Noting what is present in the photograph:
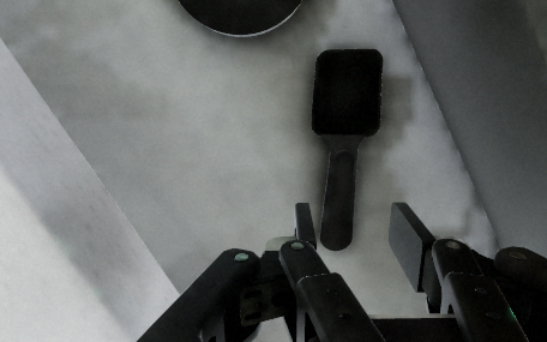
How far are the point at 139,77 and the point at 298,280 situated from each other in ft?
0.654

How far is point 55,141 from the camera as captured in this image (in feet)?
0.412

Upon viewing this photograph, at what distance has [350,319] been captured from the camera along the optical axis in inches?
3.25

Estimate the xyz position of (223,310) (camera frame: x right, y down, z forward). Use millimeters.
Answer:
(-13, 37, 99)

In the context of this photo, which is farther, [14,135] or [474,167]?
[474,167]

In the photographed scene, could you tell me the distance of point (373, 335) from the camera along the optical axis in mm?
78

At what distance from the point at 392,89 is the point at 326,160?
0.068 m

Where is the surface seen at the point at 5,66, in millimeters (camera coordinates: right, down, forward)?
(-89, -35, 119)

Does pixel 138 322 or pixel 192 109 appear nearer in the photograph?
pixel 138 322

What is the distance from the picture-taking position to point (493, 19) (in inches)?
5.47

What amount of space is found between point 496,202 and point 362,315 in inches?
8.05

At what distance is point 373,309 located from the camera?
0.300 m

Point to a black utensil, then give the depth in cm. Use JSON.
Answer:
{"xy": [337, 93], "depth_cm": 24.3}

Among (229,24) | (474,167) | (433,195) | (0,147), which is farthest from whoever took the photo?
(433,195)

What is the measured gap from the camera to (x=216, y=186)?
27.1 cm

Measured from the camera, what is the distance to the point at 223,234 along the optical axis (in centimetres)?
28.2

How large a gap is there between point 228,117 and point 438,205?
171 mm

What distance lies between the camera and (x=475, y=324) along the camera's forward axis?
0.081m
